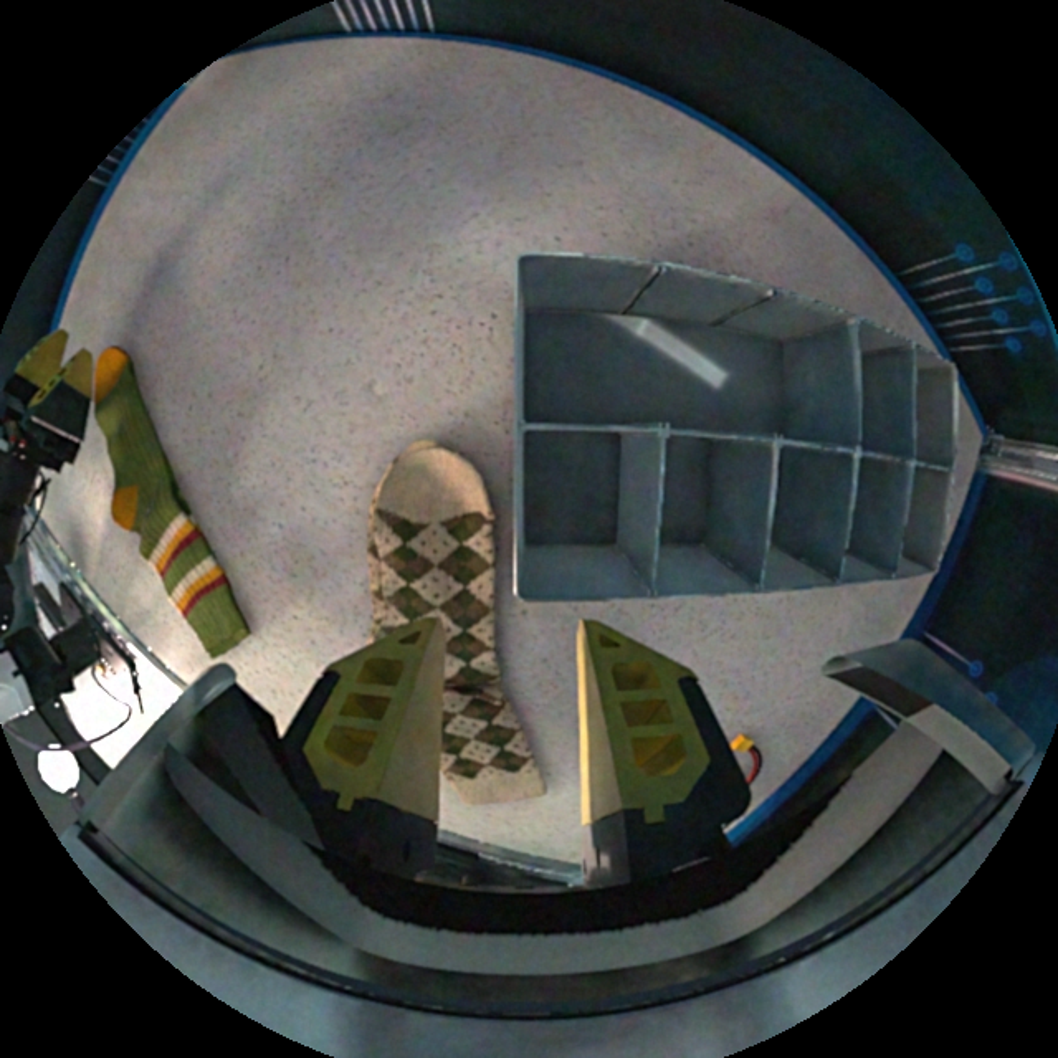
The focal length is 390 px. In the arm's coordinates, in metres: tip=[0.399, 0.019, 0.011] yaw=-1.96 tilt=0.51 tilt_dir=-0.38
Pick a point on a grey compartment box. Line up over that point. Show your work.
Grey compartment box: pixel (615, 435)
Going straight down, the gripper lands at: (515, 567)
Gap right in the image: about 0.059 m
Gap up in the image: about 0.057 m
Image right, in the arm's axes = (cos(yaw), sin(yaw)) = (cos(-1.96), sin(-1.96)) = (-0.379, -0.925)
Image up, in the arm's axes = (-sin(yaw), cos(yaw)) = (0.925, -0.379)
Move = gap right * image right + gap up * image up = 0.059 * (-0.379, -0.925) + 0.057 * (0.925, -0.379) = (0.030, -0.076) m
Goal = tip + move = (0.399, 0.019) + (0.030, -0.076) = (0.429, -0.057) m
Distance to move = sqrt(0.030^2 + (-0.076)^2) = 0.082 m
Lined up before the move (within 0.02 m)? 0.082 >= 0.02, so no
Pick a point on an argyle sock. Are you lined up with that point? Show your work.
Argyle sock: pixel (432, 506)
Going straight down, the gripper lands at: (515, 567)
Gap right in the image: about -0.052 m
Gap up in the image: about 0.014 m
Image right, in the arm's axes = (cos(yaw), sin(yaw)) = (cos(-1.96), sin(-1.96)) = (-0.379, -0.925)
Image up, in the arm's axes = (-sin(yaw), cos(yaw)) = (0.925, -0.379)
Move = gap right * image right + gap up * image up = -0.052 * (-0.379, -0.925) + 0.014 * (0.925, -0.379) = (0.033, 0.043) m
Goal = tip + move = (0.399, 0.019) + (0.033, 0.043) = (0.432, 0.062) m
Distance to move = sqrt(0.033^2 + 0.043^2) = 0.054 m
Lined up (within 0.02 m)? 0.054 >= 0.02, so no
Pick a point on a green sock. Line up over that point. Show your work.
Green sock: pixel (126, 415)
Going straight down, the gripper lands at: (515, 567)
Gap right in the image: about -0.362 m
Gap up in the image: about 0.105 m
Image right, in the arm's axes = (cos(yaw), sin(yaw)) = (cos(-1.96), sin(-1.96)) = (-0.379, -0.925)
Image up, in the arm's axes = (-sin(yaw), cos(yaw)) = (0.925, -0.379)
Move = gap right * image right + gap up * image up = -0.362 * (-0.379, -0.925) + 0.105 * (0.925, -0.379) = (0.234, 0.295) m
Goal = tip + move = (0.399, 0.019) + (0.234, 0.295) = (0.633, 0.314) m
Distance to move = sqrt(0.234^2 + 0.295^2) = 0.377 m
Lined up before the move (within 0.02 m)? 0.377 >= 0.02, so no
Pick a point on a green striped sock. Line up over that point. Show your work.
Green striped sock: pixel (220, 647)
Going straight down, the gripper lands at: (515, 567)
Gap right in the image: about -0.275 m
Gap up in the image: about -0.113 m
Image right, in the arm's axes = (cos(yaw), sin(yaw)) = (cos(-1.96), sin(-1.96)) = (-0.379, -0.925)
Image up, in the arm's axes = (-sin(yaw), cos(yaw)) = (0.925, -0.379)
Move = gap right * image right + gap up * image up = -0.275 * (-0.379, -0.925) + (-0.113) * (0.925, -0.379) = (0.000, 0.297) m
Goal = tip + move = (0.399, 0.019) + (0.000, 0.297) = (0.399, 0.316) m
Distance to move = sqrt(0.000^2 + 0.297^2) = 0.297 m
Lined up before the move (within 0.02 m)? 0.297 >= 0.02, so no
